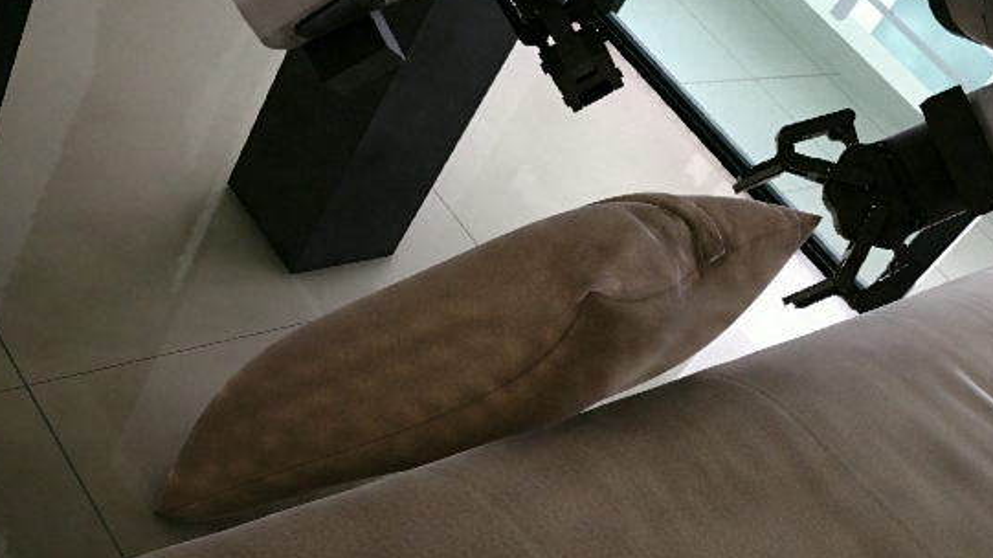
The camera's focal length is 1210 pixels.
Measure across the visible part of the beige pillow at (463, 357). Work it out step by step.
True span ~ 55.2 cm
Endpoints: (165, 485), (804, 211)
Span in pixels = sqrt((804 - 165)**2 + (485 - 211)**2) = 695 px
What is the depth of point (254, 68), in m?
1.510
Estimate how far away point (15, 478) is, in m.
0.963
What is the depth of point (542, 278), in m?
0.727
